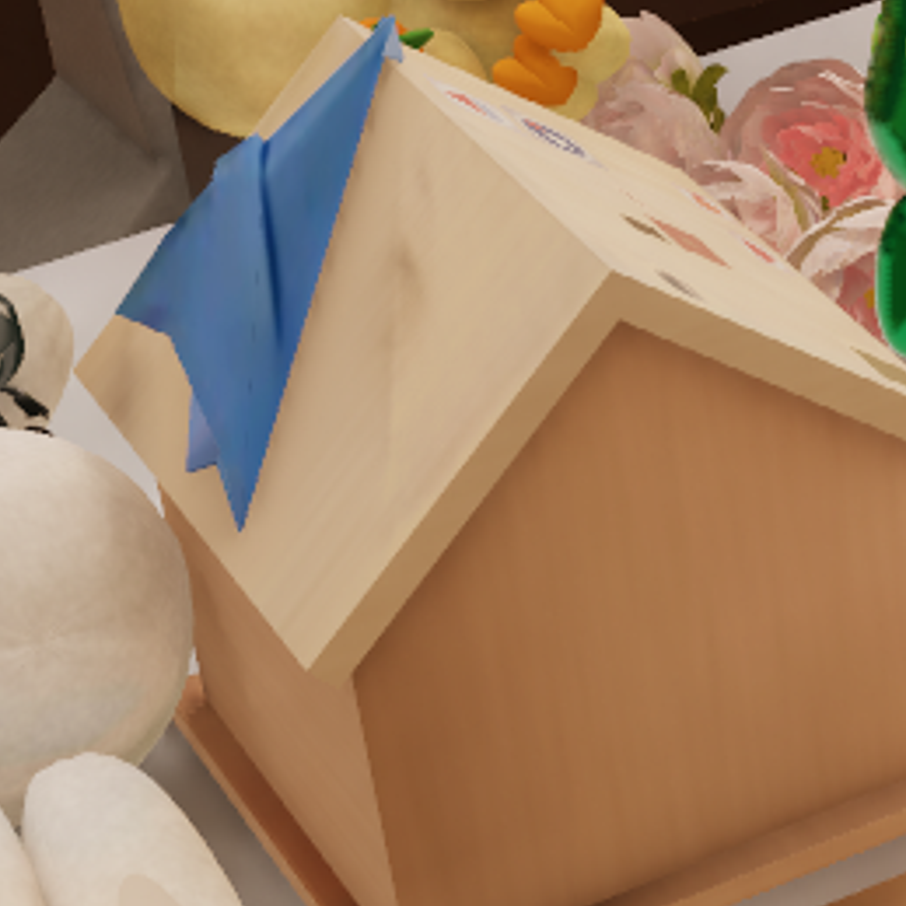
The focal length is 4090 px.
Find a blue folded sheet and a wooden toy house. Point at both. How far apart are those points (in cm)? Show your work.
Blue folded sheet: at (197, 281), depth ~ 135.2 cm
Wooden toy house: at (508, 470), depth ~ 130.3 cm
Gap across the image ~ 12.5 cm
Depth gap = 135.2 - 130.3 = 4.9 cm
Straight-line distance = sqrt(gap across the image**2 + depth gap**2) = sqrt(12.5**2 + 4.9**2) = 13.4 cm
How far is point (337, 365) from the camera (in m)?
1.347
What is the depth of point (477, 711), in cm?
133.9
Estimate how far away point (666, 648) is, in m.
1.367
